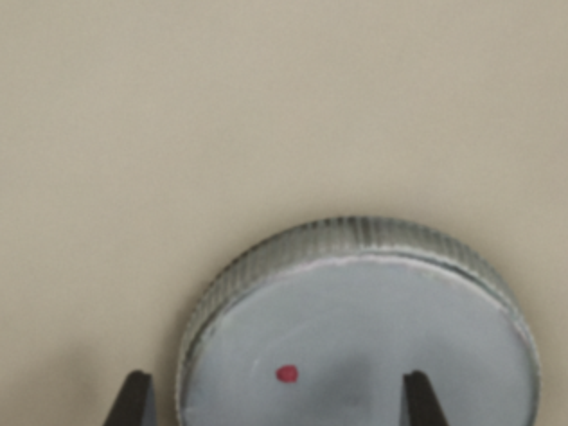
Point (326, 58) has a depth from the camera of 0.133 m.
From the lens, point (450, 9) is about 0.130 m away.
Judging by eye, point (284, 2) is 0.129 m from the camera.
